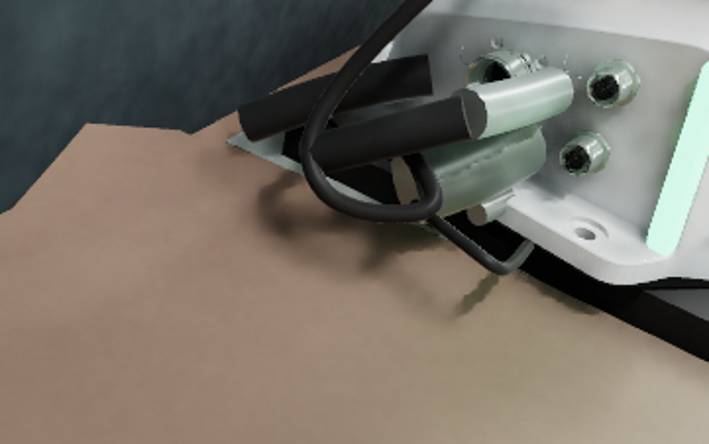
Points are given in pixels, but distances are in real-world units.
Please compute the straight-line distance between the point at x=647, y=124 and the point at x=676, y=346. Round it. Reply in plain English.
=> approx 9 centimeters
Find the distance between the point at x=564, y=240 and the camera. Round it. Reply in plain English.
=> I'd say 32 centimeters.
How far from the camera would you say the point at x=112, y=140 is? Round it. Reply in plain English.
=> It's about 37 centimeters away.
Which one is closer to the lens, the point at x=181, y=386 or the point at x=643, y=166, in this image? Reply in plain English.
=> The point at x=181, y=386 sits closer.
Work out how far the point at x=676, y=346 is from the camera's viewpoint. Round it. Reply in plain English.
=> The depth is 33 centimeters.
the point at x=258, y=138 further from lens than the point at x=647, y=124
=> yep
